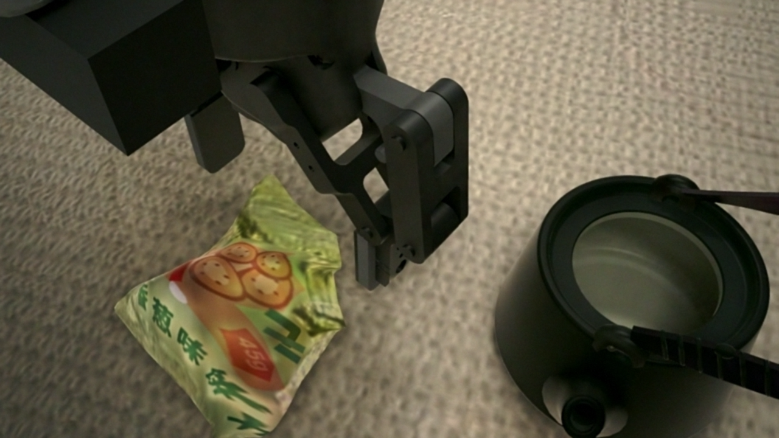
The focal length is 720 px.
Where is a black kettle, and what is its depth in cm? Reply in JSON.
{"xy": [635, 296], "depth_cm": 29.7}
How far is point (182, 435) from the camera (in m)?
0.266
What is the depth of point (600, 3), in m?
0.425
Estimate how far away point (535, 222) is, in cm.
32.7
